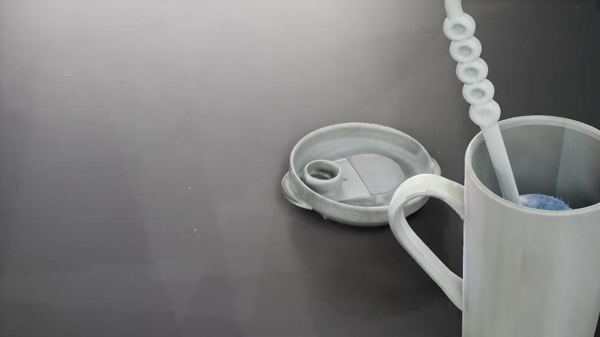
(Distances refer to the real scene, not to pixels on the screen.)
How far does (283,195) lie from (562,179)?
197 mm

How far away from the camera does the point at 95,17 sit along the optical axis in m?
1.32

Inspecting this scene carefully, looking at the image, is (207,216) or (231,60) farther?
(231,60)

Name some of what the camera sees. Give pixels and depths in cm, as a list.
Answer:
- cup lid (345, 169): 117.4 cm
- bottle brush (483, 91): 97.8 cm

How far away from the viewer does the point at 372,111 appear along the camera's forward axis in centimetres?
124.0

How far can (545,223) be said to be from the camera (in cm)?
96.5

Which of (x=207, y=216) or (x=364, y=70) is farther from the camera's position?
(x=364, y=70)

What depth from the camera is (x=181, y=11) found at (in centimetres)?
132.6

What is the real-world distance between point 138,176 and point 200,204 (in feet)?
0.15

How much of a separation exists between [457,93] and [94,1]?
26.3 centimetres

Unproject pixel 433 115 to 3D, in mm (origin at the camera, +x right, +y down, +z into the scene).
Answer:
(85, -34, 1238)

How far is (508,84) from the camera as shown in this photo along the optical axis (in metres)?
1.27

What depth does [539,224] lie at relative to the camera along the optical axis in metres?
0.97

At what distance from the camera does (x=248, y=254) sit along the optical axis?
112.5cm

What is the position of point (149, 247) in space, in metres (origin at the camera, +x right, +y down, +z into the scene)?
(-0.087, 0.046, 1.127)

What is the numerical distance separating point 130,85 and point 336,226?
191 millimetres

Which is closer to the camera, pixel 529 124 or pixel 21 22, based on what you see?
pixel 529 124

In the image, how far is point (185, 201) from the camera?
1162 millimetres
